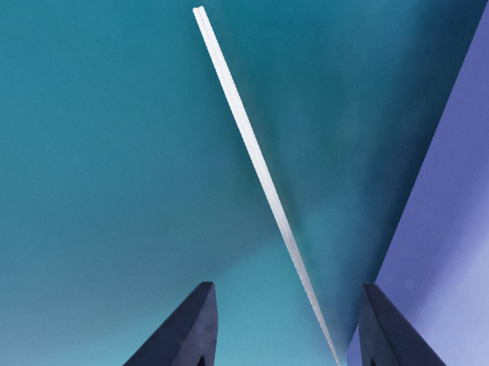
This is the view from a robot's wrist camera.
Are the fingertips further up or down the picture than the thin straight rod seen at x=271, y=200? Down
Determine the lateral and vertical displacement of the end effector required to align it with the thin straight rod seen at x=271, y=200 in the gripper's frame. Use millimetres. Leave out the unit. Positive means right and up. -4, 23
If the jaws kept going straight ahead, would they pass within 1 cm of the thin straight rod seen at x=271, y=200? Nope
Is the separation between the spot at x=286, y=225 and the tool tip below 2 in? Yep
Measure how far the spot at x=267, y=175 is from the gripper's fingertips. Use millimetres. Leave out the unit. 32
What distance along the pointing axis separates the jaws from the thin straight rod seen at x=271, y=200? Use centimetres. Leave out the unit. 0.8
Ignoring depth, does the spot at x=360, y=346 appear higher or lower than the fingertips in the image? Lower
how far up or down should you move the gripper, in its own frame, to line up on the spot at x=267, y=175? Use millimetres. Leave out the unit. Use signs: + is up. 31
